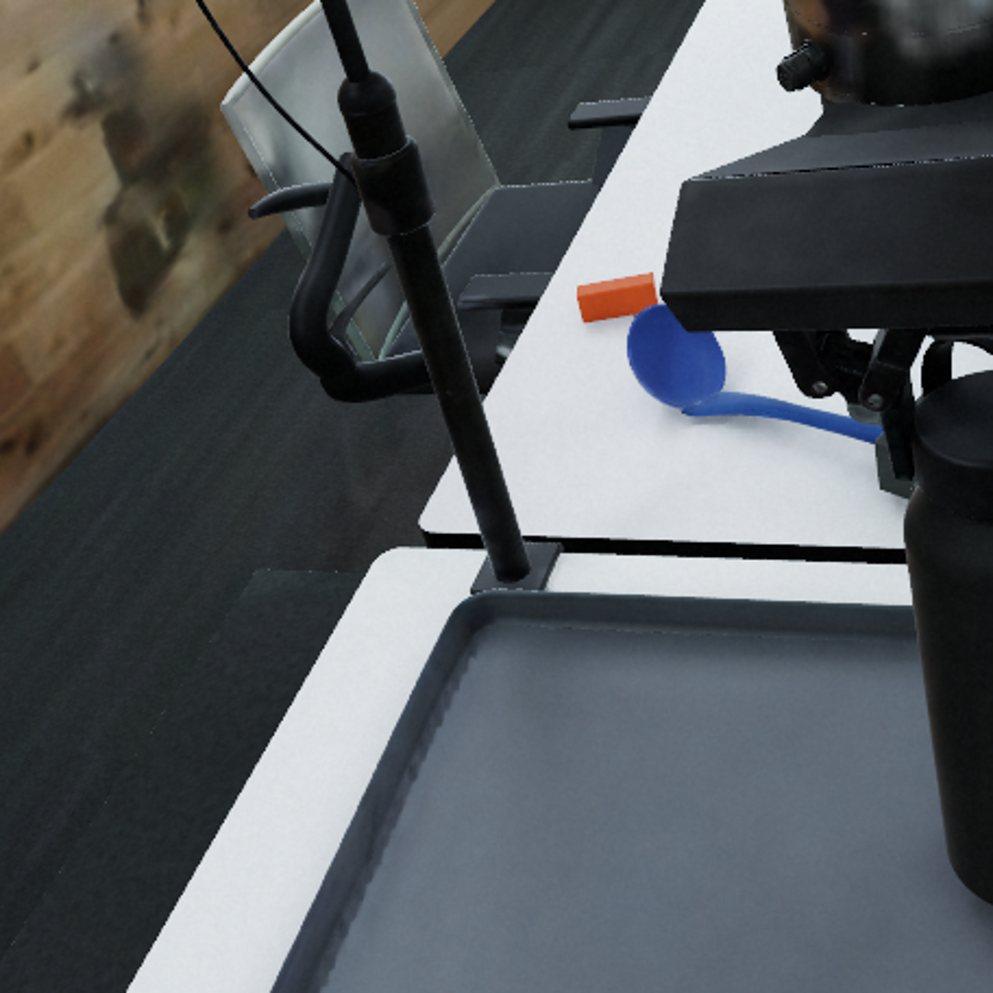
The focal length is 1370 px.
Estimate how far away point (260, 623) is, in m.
2.118
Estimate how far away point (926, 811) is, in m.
0.663
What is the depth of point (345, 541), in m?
2.243
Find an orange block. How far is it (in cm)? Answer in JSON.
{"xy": [628, 292], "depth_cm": 110.2}
